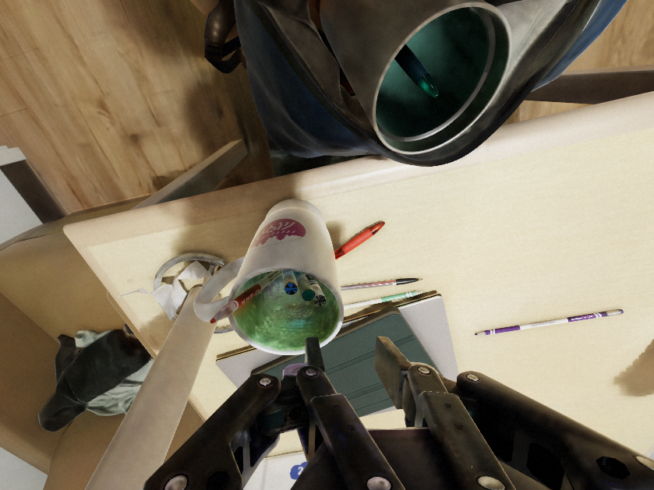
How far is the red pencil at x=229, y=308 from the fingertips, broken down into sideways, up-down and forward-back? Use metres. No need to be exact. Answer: 0.07 meters to the left, 0.02 meters up and 0.03 meters forward
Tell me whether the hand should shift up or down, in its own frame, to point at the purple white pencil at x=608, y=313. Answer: down
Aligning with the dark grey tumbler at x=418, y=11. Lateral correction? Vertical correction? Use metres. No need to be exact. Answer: 0.03 meters to the right and 0.18 meters up
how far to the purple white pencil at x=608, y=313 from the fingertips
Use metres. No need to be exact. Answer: 0.44 meters
